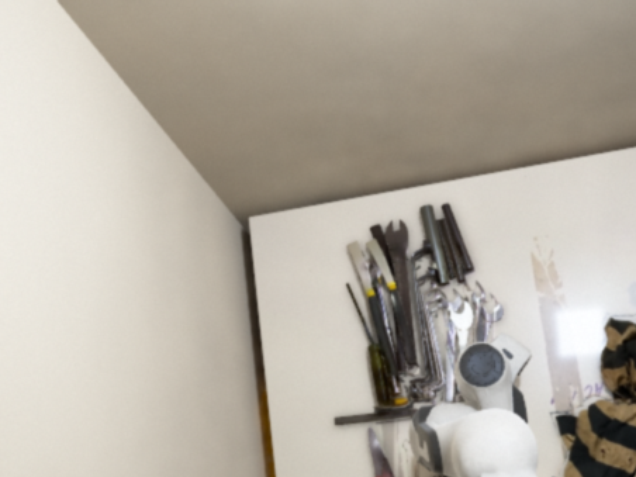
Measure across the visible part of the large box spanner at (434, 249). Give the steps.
True size: about 16.3 cm
Endpoints: (425, 205), (443, 285)
Apparent size = sqrt((443 - 425)^2 + (285 - 205)^2) = 82 px
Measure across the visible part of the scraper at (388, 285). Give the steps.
True size: about 25.3 cm
Endpoints: (372, 240), (415, 361)
Apparent size = sqrt((415 - 372)^2 + (361 - 240)^2) = 128 px
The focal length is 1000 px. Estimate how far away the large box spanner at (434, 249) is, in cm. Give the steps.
Distance = focal length * true size / apparent size = 1000 * 16.3 / 82 = 198.8 cm
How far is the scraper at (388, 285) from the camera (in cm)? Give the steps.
Distance = focal length * true size / apparent size = 1000 * 25.3 / 128 = 197.7 cm
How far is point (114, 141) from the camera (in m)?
1.374
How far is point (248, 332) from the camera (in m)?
1.970
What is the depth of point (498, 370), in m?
1.488
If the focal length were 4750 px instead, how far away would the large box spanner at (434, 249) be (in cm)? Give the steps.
Distance = focal length * true size / apparent size = 4750 * 16.3 / 82 = 944.2 cm
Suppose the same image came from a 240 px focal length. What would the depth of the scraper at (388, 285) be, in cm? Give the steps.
Distance = focal length * true size / apparent size = 240 * 25.3 / 128 = 47.4 cm
